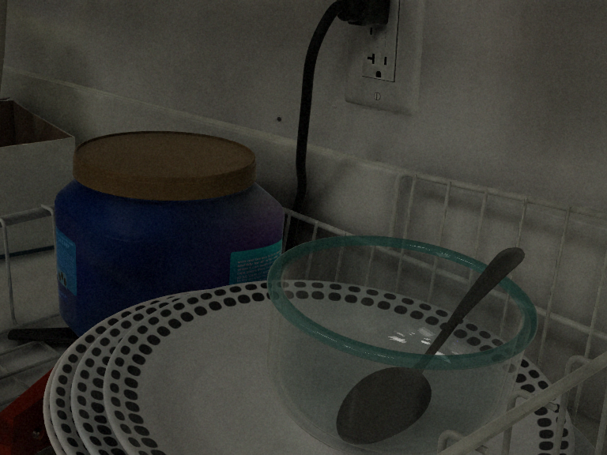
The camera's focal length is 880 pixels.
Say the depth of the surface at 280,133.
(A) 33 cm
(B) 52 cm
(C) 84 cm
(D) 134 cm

(C)

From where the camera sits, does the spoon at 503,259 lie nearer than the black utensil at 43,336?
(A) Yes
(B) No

(A)

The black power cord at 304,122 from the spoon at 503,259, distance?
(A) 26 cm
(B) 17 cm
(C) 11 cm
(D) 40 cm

(A)

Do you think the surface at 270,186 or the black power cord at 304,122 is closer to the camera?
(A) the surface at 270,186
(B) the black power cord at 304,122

(B)

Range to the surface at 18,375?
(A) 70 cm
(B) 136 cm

(A)

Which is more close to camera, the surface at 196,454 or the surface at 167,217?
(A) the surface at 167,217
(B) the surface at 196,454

(B)

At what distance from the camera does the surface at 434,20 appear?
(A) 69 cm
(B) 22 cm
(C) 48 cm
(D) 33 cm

(A)

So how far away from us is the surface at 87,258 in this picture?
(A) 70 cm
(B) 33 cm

(A)

